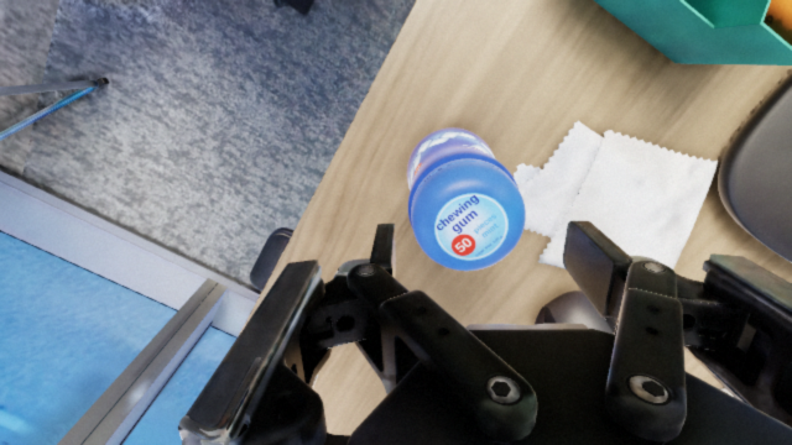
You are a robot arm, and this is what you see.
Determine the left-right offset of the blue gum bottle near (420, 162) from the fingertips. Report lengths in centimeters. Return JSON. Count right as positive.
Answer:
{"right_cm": -2.4}
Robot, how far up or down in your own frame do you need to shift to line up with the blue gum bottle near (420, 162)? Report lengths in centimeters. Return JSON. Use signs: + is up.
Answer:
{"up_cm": 1.6}
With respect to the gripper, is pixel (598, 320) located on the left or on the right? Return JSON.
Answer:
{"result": "right"}
